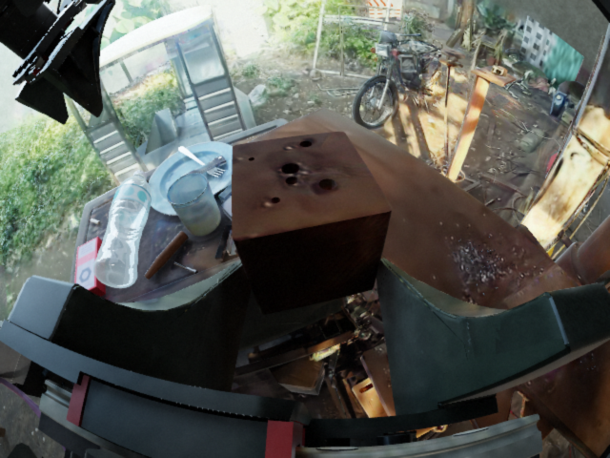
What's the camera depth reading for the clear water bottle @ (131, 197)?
~43.1 cm.
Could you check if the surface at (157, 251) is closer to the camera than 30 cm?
No.
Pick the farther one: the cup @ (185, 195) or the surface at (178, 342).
The cup @ (185, 195).
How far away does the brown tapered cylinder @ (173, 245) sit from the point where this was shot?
~42.4 cm.
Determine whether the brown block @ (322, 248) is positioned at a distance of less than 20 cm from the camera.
Yes.
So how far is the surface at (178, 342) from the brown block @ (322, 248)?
~6.8 cm.
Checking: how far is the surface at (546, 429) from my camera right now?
~12.7 cm.
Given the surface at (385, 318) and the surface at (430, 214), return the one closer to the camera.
The surface at (385, 318).
